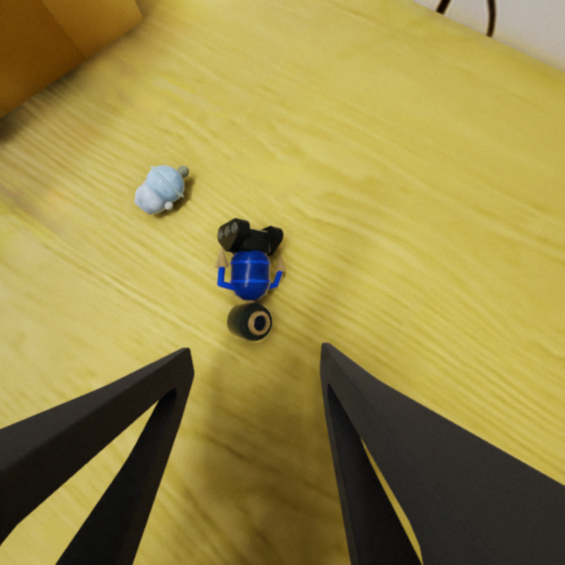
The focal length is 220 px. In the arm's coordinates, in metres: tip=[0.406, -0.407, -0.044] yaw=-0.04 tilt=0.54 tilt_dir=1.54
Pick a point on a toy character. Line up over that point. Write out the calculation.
Toy character: at (242, 323)
Going straight down, the gripper lands at: (264, 346)
Gap right in the picture ≈ -0.009 m
Gap up in the picture ≈ 0.014 m
Picture right, in the arm's axes = (cos(yaw), sin(yaw)) = (cos(-0.04), sin(-0.04)) = (0.999, -0.040)
Picture up, in the arm's axes = (-sin(yaw), cos(yaw)) = (0.040, 0.999)
Move = gap right × picture right + gap up × picture up = -0.009 × (0.999, -0.040) + 0.014 × (0.040, 0.999) = (-0.008, 0.014) m
New position = tip + move = (0.406, -0.407) + (-0.008, 0.014) = (0.398, -0.393) m
Distance to move = √((-0.008)² + 0.014²) = 0.016 m
Lined up before the move (within 0.02 m)? 0.016 < 0.02, so yes
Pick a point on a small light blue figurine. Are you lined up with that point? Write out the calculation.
Small light blue figurine: at (157, 188)
Going straight down, the gripper lands at: (264, 346)
Gap right in the picture ≈ -0.061 m
Gap up in the picture ≈ 0.090 m
Picture right, in the arm's axes = (cos(yaw), sin(yaw)) = (cos(-0.04), sin(-0.04)) = (0.999, -0.040)
Picture up, in the arm's axes = (-sin(yaw), cos(yaw)) = (0.040, 0.999)
Move = gap right × picture right + gap up × picture up = -0.061 × (0.999, -0.040) + 0.090 × (0.040, 0.999) = (-0.057, 0.092) m
New position = tip + move = (0.406, -0.407) + (-0.057, 0.092) = (0.349, -0.315) m
Distance to move = √((-0.057)² + 0.092²) = 0.108 m
Lined up (within 0.02 m)? 0.108 ≥ 0.02, so no
